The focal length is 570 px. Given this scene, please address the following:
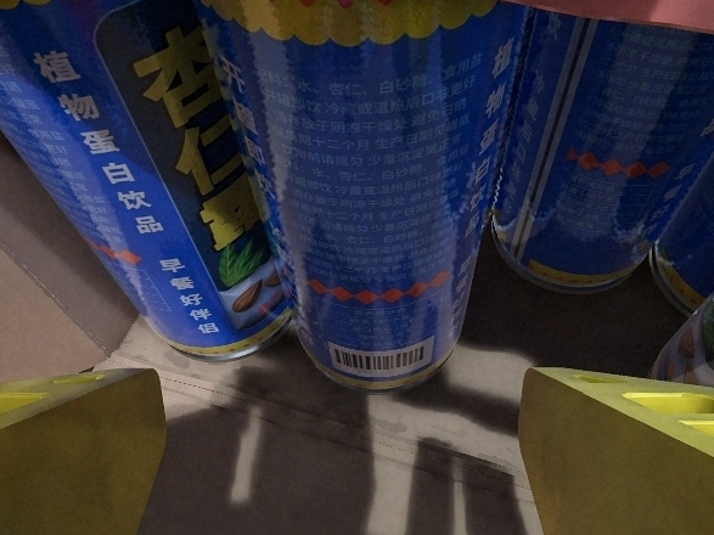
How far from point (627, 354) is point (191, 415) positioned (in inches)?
5.12

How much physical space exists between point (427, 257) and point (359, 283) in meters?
0.015

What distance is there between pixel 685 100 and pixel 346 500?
0.405 ft

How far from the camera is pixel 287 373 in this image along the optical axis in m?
0.172

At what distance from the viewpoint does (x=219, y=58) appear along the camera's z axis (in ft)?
0.271

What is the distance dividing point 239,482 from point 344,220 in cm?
9.3

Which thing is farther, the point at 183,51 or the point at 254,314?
the point at 254,314

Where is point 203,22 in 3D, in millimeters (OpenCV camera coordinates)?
(-21, -34, 80)

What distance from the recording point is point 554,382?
0.078 meters

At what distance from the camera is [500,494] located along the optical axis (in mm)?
149

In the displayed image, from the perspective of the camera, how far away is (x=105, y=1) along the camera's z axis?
0.080 meters

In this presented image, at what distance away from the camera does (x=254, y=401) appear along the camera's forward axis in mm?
166

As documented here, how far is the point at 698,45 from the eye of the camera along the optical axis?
10.5 centimetres

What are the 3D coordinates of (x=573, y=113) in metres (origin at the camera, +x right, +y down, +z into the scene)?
(0.049, -0.035, 0.129)

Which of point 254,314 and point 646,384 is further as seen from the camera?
point 254,314

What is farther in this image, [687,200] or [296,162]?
[687,200]

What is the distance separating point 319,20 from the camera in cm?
6.6

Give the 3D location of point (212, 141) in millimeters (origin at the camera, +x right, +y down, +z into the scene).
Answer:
(-28, -24, 109)

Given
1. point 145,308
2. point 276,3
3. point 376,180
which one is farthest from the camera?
point 145,308

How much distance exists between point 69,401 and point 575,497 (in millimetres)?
62

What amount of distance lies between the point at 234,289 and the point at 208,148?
0.149 ft

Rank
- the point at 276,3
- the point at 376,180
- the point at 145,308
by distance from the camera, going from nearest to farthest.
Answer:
the point at 276,3, the point at 376,180, the point at 145,308

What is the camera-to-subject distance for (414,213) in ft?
0.317
